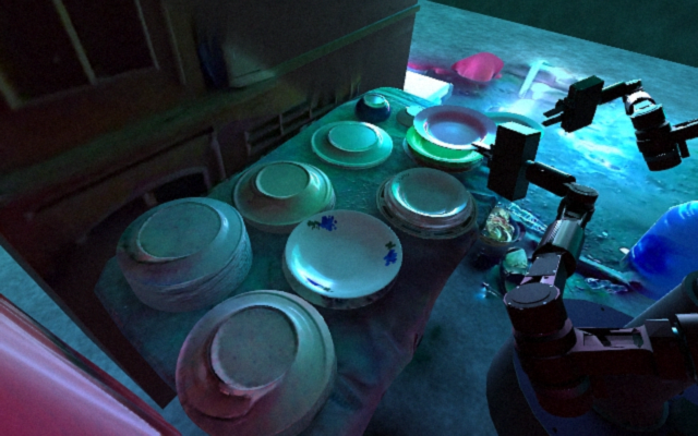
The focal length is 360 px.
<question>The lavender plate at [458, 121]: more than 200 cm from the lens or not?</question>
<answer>no</answer>
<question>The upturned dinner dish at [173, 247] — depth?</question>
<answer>66.6 cm</answer>
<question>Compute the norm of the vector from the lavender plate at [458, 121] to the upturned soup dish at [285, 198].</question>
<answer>57.5 cm</answer>
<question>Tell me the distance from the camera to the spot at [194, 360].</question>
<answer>55.3 cm</answer>
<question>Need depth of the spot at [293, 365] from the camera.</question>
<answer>53.3 cm</answer>
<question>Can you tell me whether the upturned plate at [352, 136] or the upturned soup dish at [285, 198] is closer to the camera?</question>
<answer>the upturned soup dish</answer>
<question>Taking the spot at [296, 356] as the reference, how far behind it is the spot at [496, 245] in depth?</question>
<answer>121.3 cm</answer>
